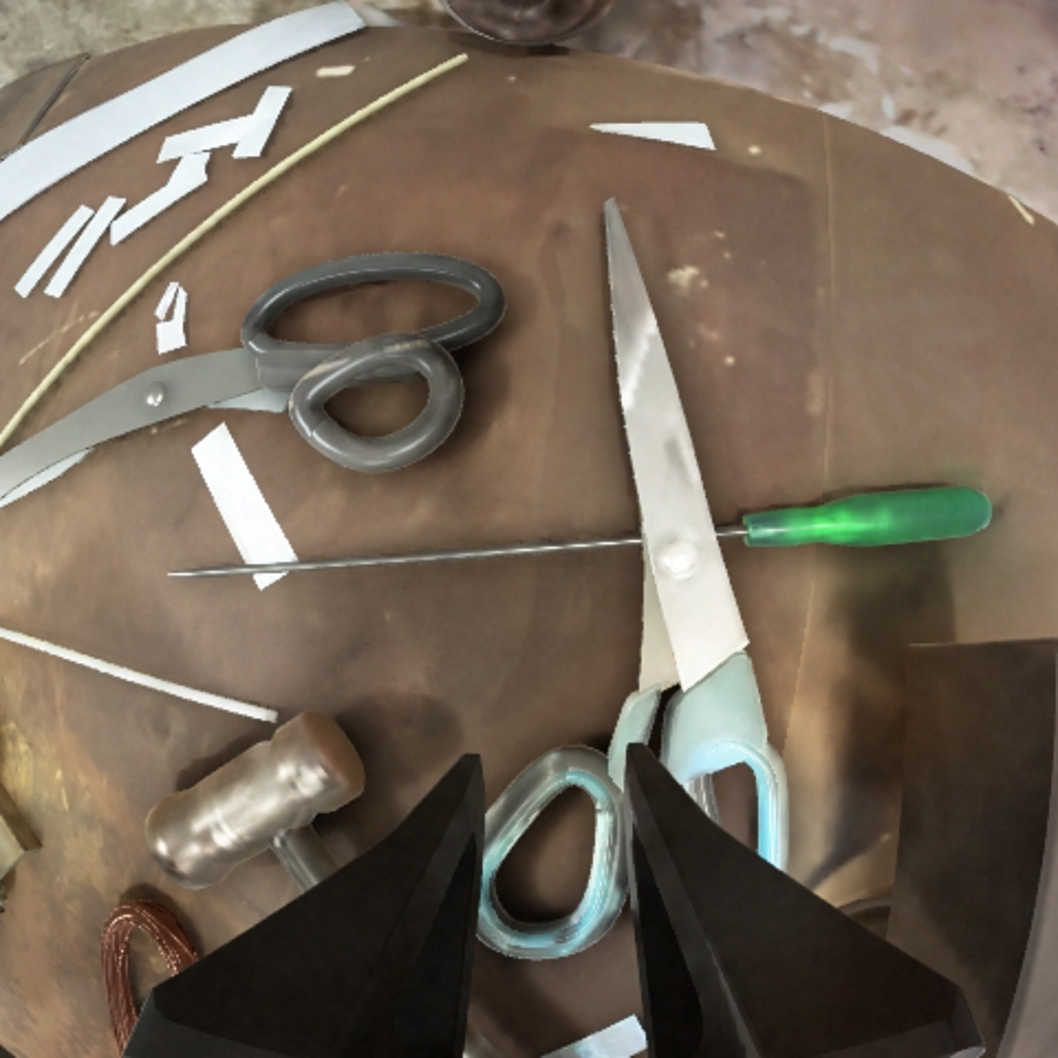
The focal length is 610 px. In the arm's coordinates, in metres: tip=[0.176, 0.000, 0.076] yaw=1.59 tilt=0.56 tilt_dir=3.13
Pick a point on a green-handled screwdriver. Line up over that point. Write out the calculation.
Green-handled screwdriver: at (867, 516)
Spot straight below the gripper: (553, 727)
Gap right in the image: about 0.095 m
Gap up in the image: about 0.058 m
Image right, in the arm's axes = (cos(yaw), sin(yaw)) = (cos(1.59), sin(1.59)) = (-0.019, 1.000)
Image up, in the arm's axes = (-sin(yaw), cos(yaw)) = (-1.000, -0.019)
Move = gap right * image right + gap up * image up = 0.095 * (-0.019, 1.000) + 0.058 * (-1.000, -0.019) = (-0.060, 0.094) m
Goal = tip + move = (0.176, 0.000) + (-0.060, 0.094) = (0.116, 0.094) m
Length of the move = sqrt((-0.060)^2 + 0.094^2) = 0.112 m
Lined up to begin with (within 0.02 m)? 0.112 >= 0.02, so no
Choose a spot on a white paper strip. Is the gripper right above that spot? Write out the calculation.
White paper strip: at (250, 519)
Spot straight below the gripper: (553, 727)
Gap right in the image: about -0.098 m
Gap up in the image: about 0.064 m
Image right, in the arm's axes = (cos(yaw), sin(yaw)) = (cos(1.59), sin(1.59)) = (-0.019, 1.000)
Image up, in the arm's axes = (-sin(yaw), cos(yaw)) = (-1.000, -0.019)
Move = gap right * image right + gap up * image up = -0.098 * (-0.019, 1.000) + 0.064 * (-1.000, -0.019) = (-0.062, -0.099) m
Goal = tip + move = (0.176, 0.000) + (-0.062, -0.099) = (0.114, -0.099) m
Length of the move = sqrt((-0.062)^2 + (-0.099)^2) = 0.117 m
Lined up (within 0.02 m)? 0.117 >= 0.02, so no
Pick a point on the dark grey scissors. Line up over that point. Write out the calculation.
Dark grey scissors: at (12, 474)
Spot straight below the gripper: (553, 727)
Gap right in the image: about -0.220 m
Gap up in the image: about 0.084 m
Image right, in the arm's axes = (cos(yaw), sin(yaw)) = (cos(1.59), sin(1.59)) = (-0.019, 1.000)
Image up, in the arm's axes = (-sin(yaw), cos(yaw)) = (-1.000, -0.019)
Move = gap right * image right + gap up * image up = -0.220 * (-0.019, 1.000) + 0.084 * (-1.000, -0.019) = (-0.080, -0.222) m
Goal = tip + move = (0.176, 0.000) + (-0.080, -0.222) = (0.096, -0.222) m
Length of the move = sqrt((-0.080)^2 + (-0.222)^2) = 0.236 m
Lined up to begin with (within 0.02 m)? 0.236 >= 0.02, so no
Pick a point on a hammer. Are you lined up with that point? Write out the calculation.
Hammer: at (192, 832)
Spot straight below the gripper: (553, 727)
Gap right in the image: about -0.102 m
Gap up in the image: about -0.032 m
Image right, in the arm's axes = (cos(yaw), sin(yaw)) = (cos(1.59), sin(1.59)) = (-0.019, 1.000)
Image up, in the arm's axes = (-sin(yaw), cos(yaw)) = (-1.000, -0.019)
Move = gap right * image right + gap up * image up = -0.102 * (-0.019, 1.000) + (-0.032) * (-1.000, -0.019) = (0.034, -0.101) m
Goal = tip + move = (0.176, 0.000) + (0.034, -0.101) = (0.210, -0.101) m
Length of the move = sqrt(0.034^2 + (-0.101)^2) = 0.107 m
Lined up (within 0.02 m)? 0.107 >= 0.02, so no
